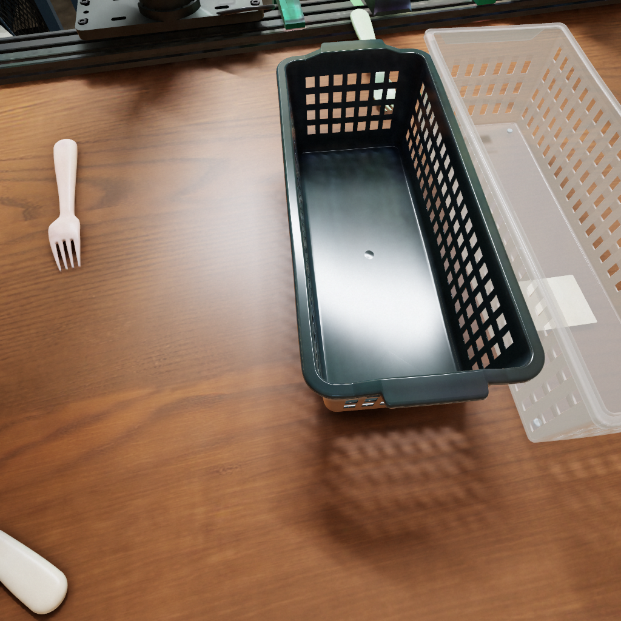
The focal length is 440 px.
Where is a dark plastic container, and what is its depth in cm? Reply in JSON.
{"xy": [362, 205], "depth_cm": 39.0}
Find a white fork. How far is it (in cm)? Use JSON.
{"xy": [20, 580], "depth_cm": 25.0}
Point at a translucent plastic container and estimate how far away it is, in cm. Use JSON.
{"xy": [525, 177], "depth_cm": 40.6}
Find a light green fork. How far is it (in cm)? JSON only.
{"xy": [366, 32], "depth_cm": 48.9}
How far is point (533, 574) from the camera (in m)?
0.26
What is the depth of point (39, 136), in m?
0.44
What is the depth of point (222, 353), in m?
0.33
